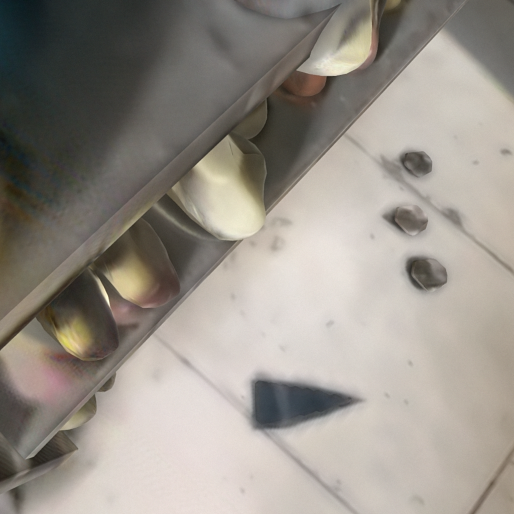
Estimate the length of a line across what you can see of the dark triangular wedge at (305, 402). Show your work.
True size: about 9.6 cm
Edges: (254, 402), (349, 402)
Size in pixels = 349 - 254 = 95 px
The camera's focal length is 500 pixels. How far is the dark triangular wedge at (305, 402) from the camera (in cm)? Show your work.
Depth = focal length * true size / size in pixels = 500 * 9.6 / 95 = 50.5 cm
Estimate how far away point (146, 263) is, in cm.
32.0
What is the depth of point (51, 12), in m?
0.17
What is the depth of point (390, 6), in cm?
46.0
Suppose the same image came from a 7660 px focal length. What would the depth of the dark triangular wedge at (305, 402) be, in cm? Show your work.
Depth = focal length * true size / size in pixels = 7660 * 9.6 / 95 = 774.1 cm
